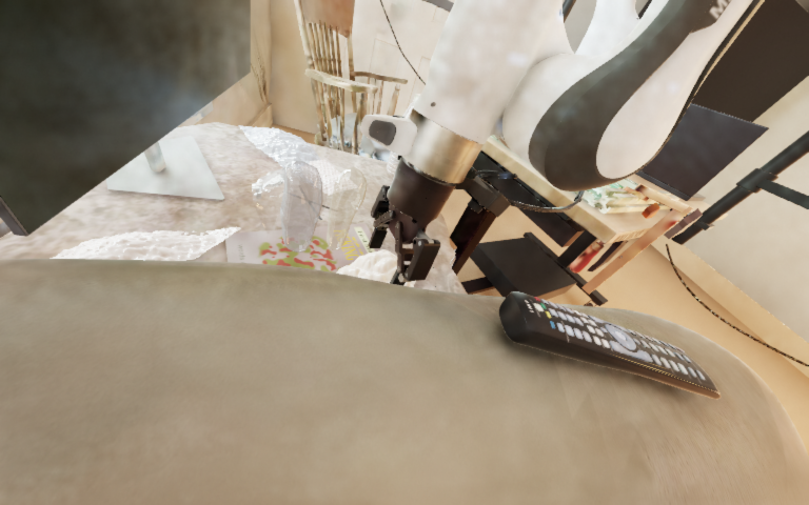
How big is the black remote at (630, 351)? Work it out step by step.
Real size ≈ 19.4 cm
Edges: (499, 311), (708, 376)
Size in the image = √((708 - 499)² + (376 - 311)²) = 219 px
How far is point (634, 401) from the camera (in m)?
0.20
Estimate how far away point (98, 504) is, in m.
0.09
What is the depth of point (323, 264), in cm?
38.8
